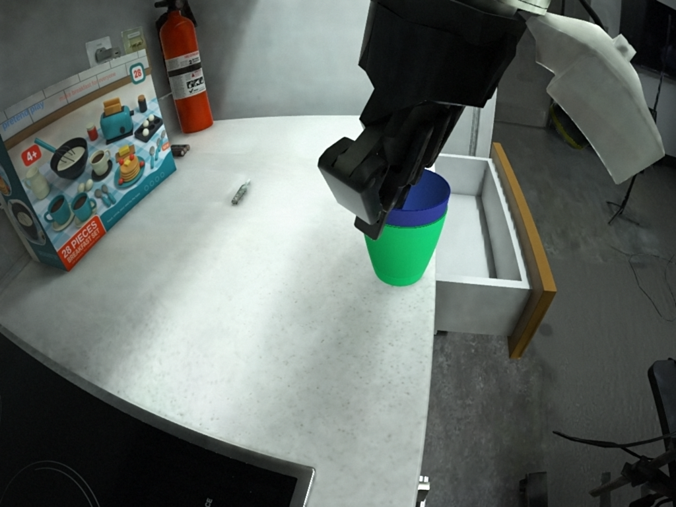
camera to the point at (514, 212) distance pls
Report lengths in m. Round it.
The point at (514, 212) sits 0.50 m from the camera.
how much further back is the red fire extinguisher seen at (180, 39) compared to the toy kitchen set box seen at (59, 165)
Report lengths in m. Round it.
Relative to the camera, the red fire extinguisher seen at (180, 39) is deeper than the toy kitchen set box seen at (59, 165) by 0.26 m.
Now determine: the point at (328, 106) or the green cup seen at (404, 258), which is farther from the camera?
Seen from the camera, of the point at (328, 106) and the green cup seen at (404, 258) the further one is the point at (328, 106).
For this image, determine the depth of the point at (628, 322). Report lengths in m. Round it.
The z-distance from the camera to the point at (628, 322) is 1.18 m.
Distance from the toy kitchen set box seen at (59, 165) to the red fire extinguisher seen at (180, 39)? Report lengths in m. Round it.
The straight-line distance between the red fire extinguisher seen at (180, 39) and the toy kitchen set box seen at (59, 165) is 0.44 m.
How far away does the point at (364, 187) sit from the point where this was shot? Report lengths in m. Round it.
The camera sees the point at (364, 187) at a depth of 0.15 m.
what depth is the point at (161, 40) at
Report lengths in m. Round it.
The point at (161, 40) lies at roughly 0.59 m from the camera.
